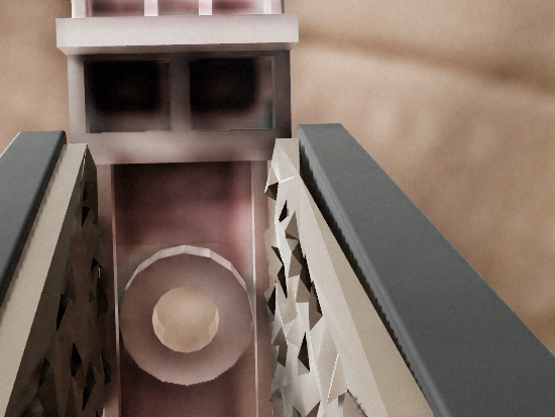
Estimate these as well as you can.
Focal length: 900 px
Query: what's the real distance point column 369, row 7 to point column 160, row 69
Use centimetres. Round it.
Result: Estimated: 3 centimetres.
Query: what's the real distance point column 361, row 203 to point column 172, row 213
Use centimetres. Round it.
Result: Estimated: 3 centimetres.
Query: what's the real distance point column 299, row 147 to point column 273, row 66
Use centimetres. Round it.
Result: Estimated: 1 centimetre.
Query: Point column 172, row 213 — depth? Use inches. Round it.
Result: About 3 inches from the camera.
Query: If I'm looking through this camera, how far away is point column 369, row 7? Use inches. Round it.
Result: That's 4 inches.
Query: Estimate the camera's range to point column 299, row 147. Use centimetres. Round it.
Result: I'd estimate 8 centimetres.
